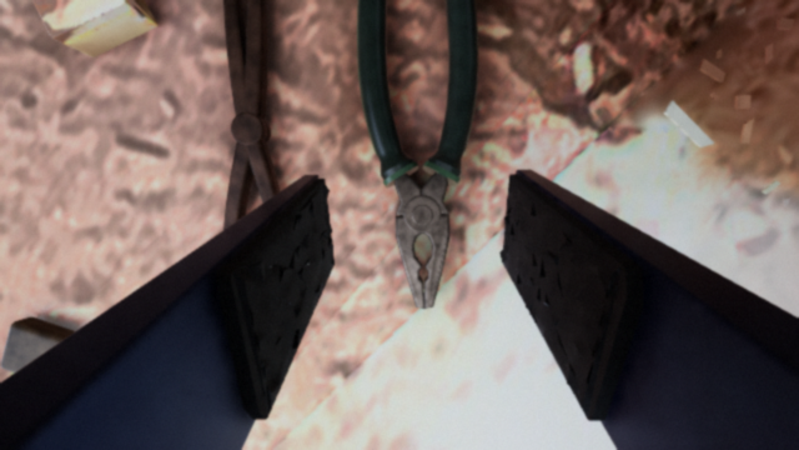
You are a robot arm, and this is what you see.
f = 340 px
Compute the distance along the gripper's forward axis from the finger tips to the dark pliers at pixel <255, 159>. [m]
0.075 m in the pointing direction.
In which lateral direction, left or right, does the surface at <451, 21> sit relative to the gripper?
Going by the photo, right.
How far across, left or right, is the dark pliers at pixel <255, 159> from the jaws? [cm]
Best guess: 7.6 cm to the left.
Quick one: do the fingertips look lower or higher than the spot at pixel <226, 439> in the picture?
In the picture, the fingertips appear higher than the spot at pixel <226, 439>.
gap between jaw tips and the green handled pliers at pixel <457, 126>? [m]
Around 0.076 m to the green handled pliers at pixel <457, 126>.
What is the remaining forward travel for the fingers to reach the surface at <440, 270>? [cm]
It's 5.2 cm.
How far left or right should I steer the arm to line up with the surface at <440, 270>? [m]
About 0.013 m to the right, I think.
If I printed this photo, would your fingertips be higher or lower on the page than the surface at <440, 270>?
In the photo, the fingertips appear higher than the surface at <440, 270>.
